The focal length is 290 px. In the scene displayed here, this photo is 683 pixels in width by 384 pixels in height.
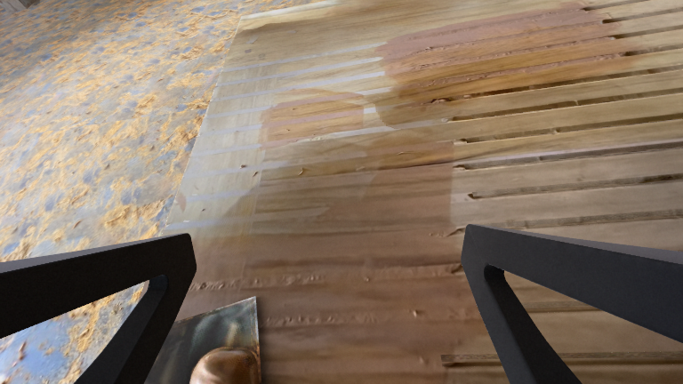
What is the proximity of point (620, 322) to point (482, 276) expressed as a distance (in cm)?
17.8

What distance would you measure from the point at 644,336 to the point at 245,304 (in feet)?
0.870

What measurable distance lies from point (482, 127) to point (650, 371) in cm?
20.5

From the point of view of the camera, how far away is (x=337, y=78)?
0.354m

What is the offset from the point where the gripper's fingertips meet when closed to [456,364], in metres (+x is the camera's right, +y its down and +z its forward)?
(0.079, 0.093, 0.090)

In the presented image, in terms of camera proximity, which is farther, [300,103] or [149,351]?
[300,103]

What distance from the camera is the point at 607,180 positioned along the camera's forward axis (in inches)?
9.04

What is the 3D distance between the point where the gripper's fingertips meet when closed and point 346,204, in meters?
0.164

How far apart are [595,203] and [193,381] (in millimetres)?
323

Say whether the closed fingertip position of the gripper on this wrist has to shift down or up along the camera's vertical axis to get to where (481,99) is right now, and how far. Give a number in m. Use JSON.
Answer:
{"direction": "up", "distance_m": 0.115}

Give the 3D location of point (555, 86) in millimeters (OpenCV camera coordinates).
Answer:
(219, -108, 292)

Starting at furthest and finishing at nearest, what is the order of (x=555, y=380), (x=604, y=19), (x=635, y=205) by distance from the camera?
(x=604, y=19)
(x=635, y=205)
(x=555, y=380)

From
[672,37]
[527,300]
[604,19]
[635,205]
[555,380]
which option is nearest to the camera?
[555,380]

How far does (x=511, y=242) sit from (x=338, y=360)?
170 millimetres

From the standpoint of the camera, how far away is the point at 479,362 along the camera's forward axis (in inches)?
7.22

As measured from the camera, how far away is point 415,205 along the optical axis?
0.246m

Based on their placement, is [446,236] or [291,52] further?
[291,52]

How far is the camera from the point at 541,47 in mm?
322

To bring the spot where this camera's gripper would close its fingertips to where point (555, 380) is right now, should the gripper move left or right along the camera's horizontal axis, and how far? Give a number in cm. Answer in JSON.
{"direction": "right", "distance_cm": 5.0}

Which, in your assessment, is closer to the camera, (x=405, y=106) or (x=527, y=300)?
(x=527, y=300)

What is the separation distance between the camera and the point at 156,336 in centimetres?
7.6

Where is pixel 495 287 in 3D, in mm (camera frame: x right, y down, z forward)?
(42, 26, 78)

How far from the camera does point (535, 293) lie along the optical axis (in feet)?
0.644

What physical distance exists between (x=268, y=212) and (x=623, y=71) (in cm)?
37.6

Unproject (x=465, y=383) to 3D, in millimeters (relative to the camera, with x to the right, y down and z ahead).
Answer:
(77, 119, 177)

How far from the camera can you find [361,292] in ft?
0.709

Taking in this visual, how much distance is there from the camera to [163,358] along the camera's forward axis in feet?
0.701
